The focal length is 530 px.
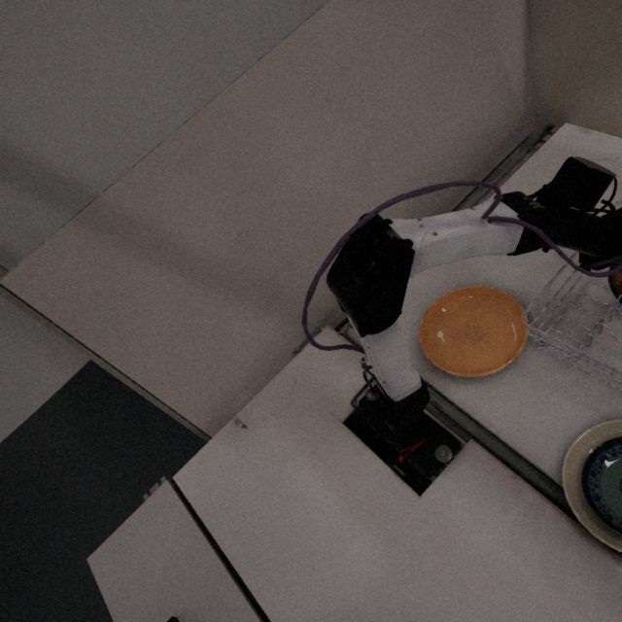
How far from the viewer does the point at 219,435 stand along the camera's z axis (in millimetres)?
1109

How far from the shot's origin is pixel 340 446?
39.04 inches

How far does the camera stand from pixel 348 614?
82.8 centimetres

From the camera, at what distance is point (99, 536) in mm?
2007

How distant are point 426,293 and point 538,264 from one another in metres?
0.226

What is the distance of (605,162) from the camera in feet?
3.708

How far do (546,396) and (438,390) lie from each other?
0.183 m

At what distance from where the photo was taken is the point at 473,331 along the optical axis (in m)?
1.014

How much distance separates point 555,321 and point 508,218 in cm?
37.1

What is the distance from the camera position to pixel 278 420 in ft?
3.527

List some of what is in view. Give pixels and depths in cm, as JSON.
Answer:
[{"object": "light orange plate", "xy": [488, 333], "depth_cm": 100.1}, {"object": "white wire dish rack", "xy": [569, 347], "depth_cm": 81.9}]

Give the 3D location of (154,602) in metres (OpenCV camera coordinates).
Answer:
(-0.284, 0.527, 0.962)

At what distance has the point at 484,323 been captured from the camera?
3.334 feet

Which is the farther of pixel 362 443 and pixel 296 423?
pixel 296 423

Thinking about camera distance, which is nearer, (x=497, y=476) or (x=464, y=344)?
(x=497, y=476)

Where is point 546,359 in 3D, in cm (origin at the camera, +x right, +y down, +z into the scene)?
(41.7, 8.5, 94.0)

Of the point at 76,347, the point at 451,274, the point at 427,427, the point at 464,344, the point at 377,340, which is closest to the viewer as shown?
the point at 377,340

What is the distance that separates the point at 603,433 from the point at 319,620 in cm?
53.2
